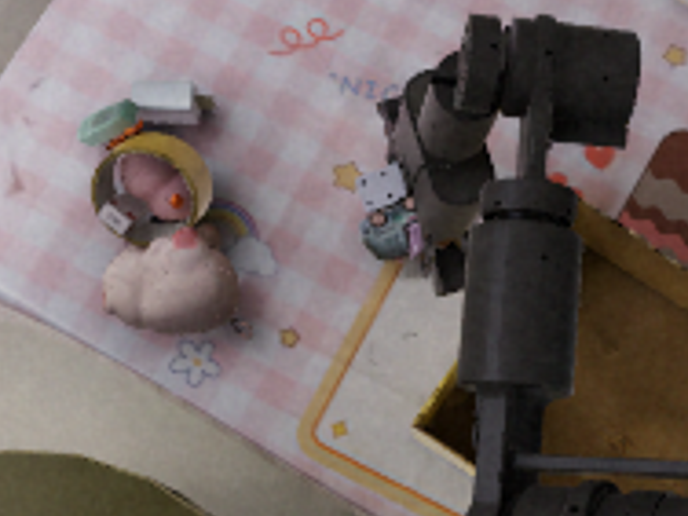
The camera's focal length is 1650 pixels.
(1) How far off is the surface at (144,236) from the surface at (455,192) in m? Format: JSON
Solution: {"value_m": 0.34}
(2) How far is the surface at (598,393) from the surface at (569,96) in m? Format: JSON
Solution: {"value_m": 0.43}
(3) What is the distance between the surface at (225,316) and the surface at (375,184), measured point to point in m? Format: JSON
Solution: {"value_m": 0.19}
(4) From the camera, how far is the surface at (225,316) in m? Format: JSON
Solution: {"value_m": 1.30}
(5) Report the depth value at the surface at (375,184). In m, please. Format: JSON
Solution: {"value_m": 1.18}
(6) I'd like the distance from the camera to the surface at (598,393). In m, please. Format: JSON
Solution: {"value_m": 1.32}
